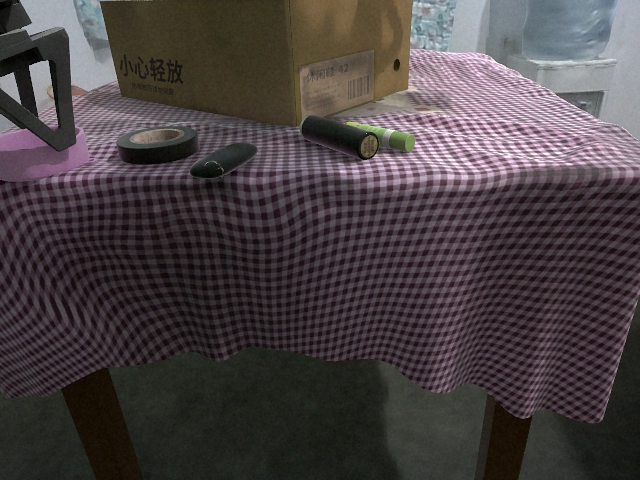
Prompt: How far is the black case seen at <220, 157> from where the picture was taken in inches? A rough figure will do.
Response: 13 inches

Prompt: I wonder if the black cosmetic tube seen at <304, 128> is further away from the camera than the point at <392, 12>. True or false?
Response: false

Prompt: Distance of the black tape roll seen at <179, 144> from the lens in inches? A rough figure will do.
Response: 15 inches

